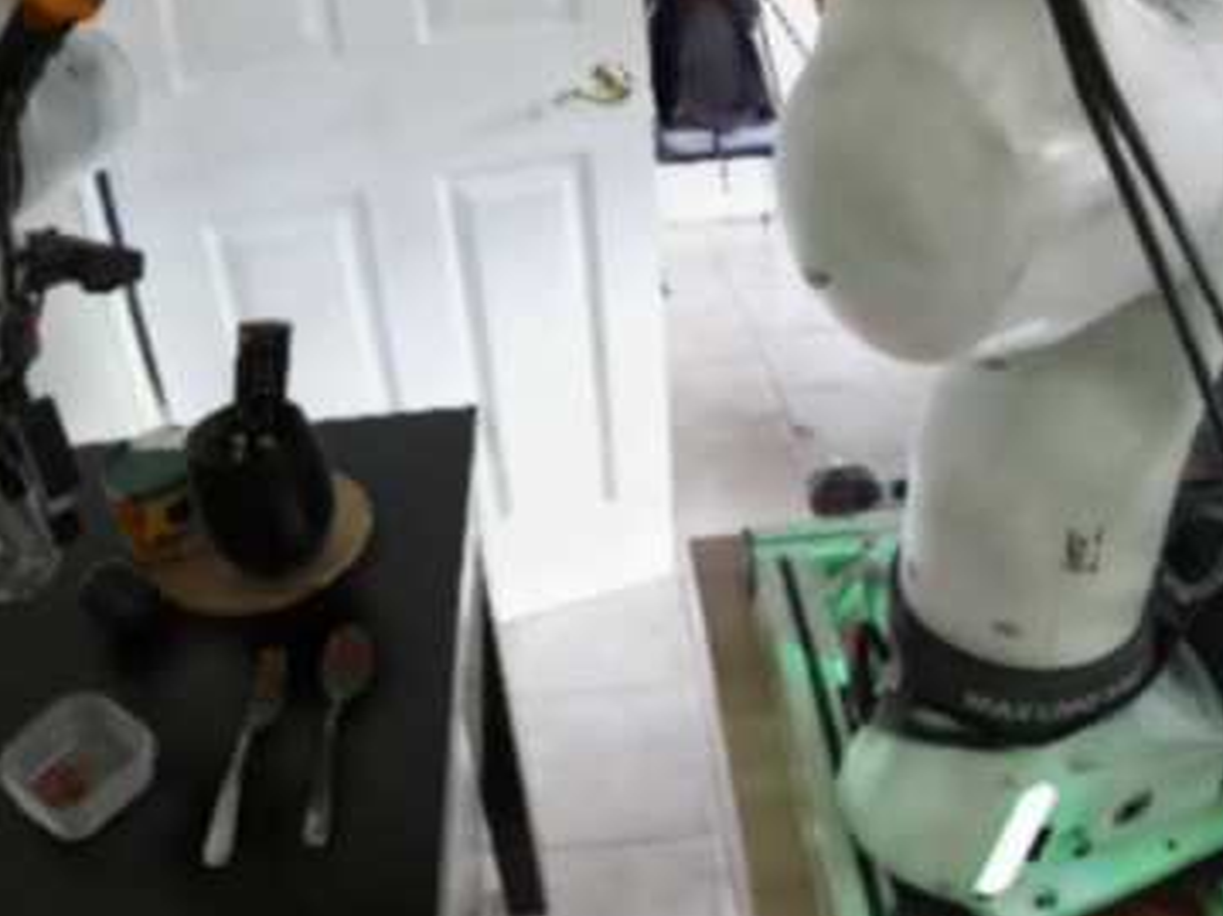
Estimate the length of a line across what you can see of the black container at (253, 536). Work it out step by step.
True span ≈ 9.9 cm
Edge pixels: (194, 507), (331, 473)
Span in the image = sqrt((331 - 194)^2 + (507 - 473)^2) = 141 px
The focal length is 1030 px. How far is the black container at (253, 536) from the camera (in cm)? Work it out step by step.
Depth = focal length * true span / span in the image = 1030 * 9.9 / 141 = 72.3 cm
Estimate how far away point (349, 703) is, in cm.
62.0
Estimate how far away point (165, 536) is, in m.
0.728
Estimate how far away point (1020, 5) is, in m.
0.238
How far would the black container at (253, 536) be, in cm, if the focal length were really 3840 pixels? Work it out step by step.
Depth = focal length * true span / span in the image = 3840 * 9.9 / 141 = 269.6 cm
